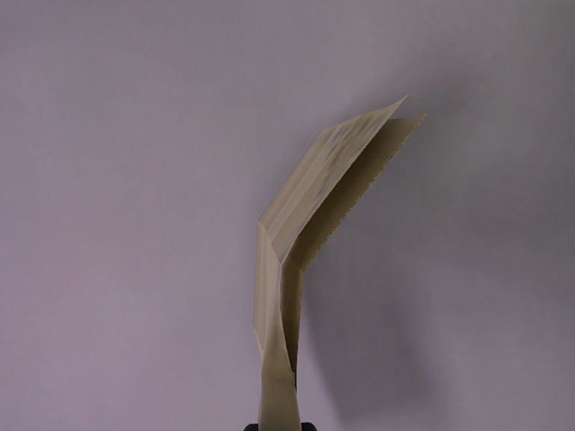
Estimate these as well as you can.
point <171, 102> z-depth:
8.5 inches.
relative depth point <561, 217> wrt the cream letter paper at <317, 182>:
3.2 inches.
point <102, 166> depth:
8.9 inches.
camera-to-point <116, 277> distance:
9.4 inches.
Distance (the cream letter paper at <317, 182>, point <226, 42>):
4.7 inches.
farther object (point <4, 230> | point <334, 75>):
Point <4, 230>.
